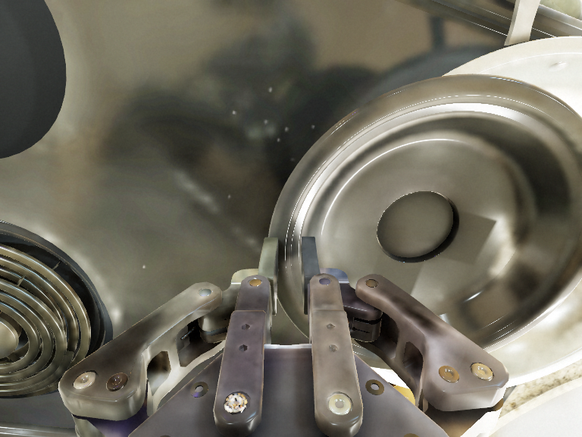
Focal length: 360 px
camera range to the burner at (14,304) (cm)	31
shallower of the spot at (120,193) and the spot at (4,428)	spot at (120,193)
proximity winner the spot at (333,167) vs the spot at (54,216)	spot at (333,167)
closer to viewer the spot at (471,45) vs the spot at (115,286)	spot at (471,45)
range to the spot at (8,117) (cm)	30
